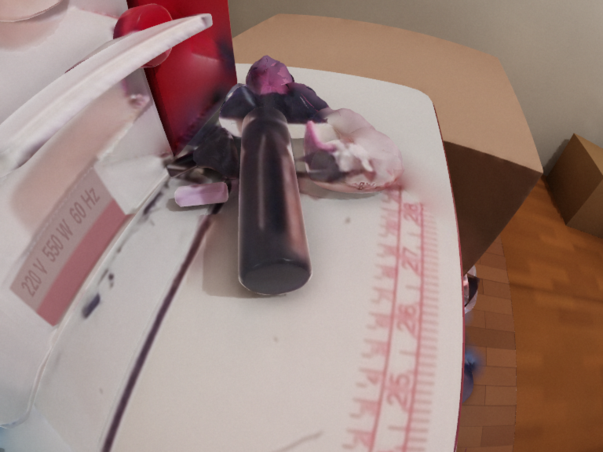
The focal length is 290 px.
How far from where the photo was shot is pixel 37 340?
0.222ft

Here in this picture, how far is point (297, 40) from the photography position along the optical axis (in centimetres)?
44.5

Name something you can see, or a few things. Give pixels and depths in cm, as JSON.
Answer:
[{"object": "small pale pink block", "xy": [192, 197], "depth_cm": 11.6}]

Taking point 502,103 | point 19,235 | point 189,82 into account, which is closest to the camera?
point 19,235

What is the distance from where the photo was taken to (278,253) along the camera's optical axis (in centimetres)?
8.2

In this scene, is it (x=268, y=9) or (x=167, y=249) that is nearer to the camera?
(x=167, y=249)

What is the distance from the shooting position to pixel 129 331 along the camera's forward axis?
0.09 m

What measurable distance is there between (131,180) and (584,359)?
1513mm

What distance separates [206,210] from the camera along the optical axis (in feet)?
0.40

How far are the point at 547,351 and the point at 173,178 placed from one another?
51.14 inches

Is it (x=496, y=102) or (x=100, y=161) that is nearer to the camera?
(x=100, y=161)

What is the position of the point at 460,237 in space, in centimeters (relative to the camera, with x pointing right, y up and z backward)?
(21.1, -1.5, -34.9)

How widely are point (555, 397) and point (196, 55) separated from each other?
52.41 inches

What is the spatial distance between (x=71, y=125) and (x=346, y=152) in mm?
108

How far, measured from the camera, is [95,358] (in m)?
0.08

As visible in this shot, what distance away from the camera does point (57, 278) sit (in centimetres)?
7.8

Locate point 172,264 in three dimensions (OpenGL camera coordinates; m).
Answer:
(-0.050, -0.015, -0.105)

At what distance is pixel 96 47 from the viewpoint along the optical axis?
71 mm
